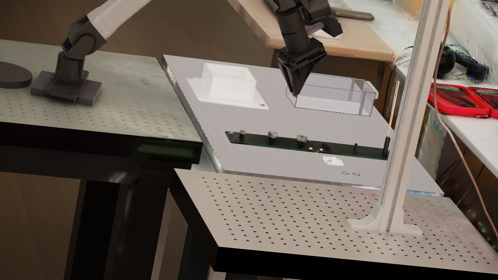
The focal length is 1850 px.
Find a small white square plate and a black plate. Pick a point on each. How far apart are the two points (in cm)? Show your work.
Small white square plate: at (337, 161), depth ≈ 408.6 cm
Black plate: at (301, 146), depth ≈ 414.6 cm
Gap in the image plane ≈ 8.5 cm
Depth gap = 414.6 − 408.6 = 6.0 cm
Distance = √(gap in the image plane² + depth gap²) = √(8.5² + 6.0²) = 10.4 cm
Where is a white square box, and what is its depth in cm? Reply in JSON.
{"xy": [215, 81], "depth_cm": 435.5}
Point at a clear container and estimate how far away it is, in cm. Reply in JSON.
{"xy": [338, 92], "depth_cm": 443.6}
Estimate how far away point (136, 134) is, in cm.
397.8
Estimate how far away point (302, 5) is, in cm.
420.9
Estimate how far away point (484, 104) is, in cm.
491.4
